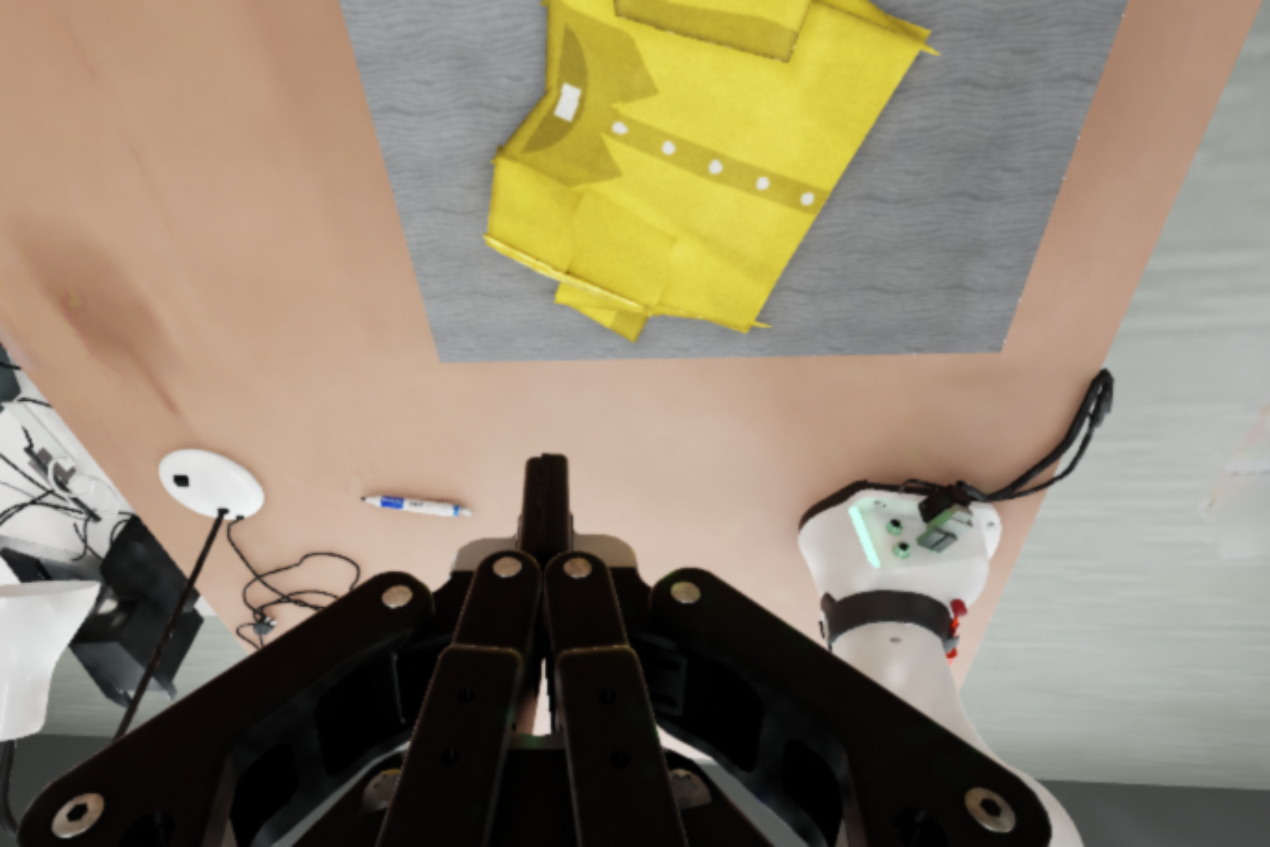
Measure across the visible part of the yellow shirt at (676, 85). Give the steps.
True size ≈ 23.5 cm
Edges: (541, 1), (834, 184)
Size in pixels = sqrt((834 - 541)^2 + (184 - 1)^2) = 345 px
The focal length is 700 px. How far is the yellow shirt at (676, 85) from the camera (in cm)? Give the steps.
Depth = focal length * true size / size in pixels = 700 * 23.5 / 345 = 47.7 cm
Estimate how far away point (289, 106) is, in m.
0.60
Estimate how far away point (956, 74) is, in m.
0.45
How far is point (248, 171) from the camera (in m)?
0.65
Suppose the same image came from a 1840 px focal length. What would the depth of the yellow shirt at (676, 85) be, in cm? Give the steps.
Depth = focal length * true size / size in pixels = 1840 * 23.5 / 345 = 125.3 cm
